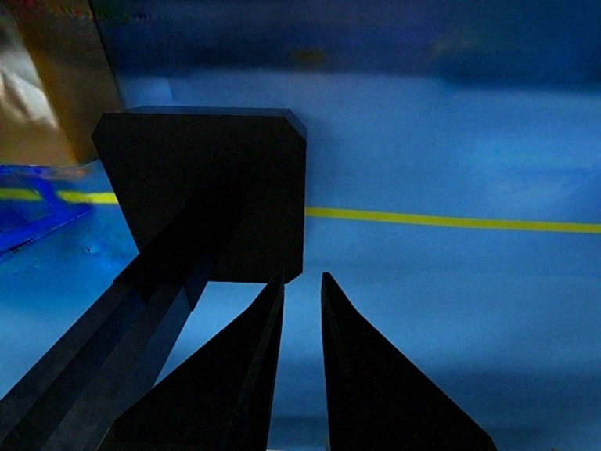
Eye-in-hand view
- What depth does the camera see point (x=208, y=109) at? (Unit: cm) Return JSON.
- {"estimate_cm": 75.3}
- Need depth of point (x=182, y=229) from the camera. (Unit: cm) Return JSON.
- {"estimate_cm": 64.7}
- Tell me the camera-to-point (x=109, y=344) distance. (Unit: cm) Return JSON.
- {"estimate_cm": 41.4}
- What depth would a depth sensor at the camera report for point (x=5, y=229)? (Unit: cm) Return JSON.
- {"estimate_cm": 104.3}
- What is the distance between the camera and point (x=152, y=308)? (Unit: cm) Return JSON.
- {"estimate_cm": 42.6}
